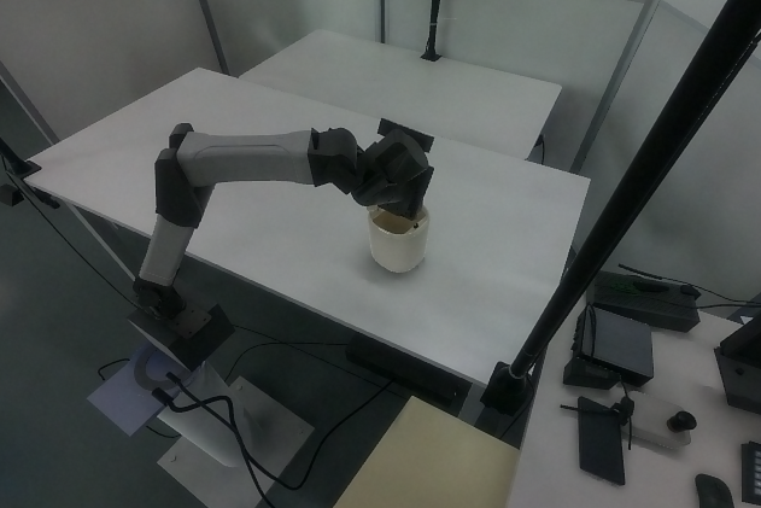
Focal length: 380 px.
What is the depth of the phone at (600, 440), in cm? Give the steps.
Physical span ~ 12.2 cm
Opposite edges: (600, 414), (602, 478)
Span in the image = sqrt((602 - 600)**2 + (478 - 414)**2) = 64 px
Distance = focal length * physical span / span in the image = 380 * 12.2 / 64 = 72.4 cm
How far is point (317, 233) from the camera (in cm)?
101.5
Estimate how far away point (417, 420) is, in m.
0.784
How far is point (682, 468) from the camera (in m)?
0.718
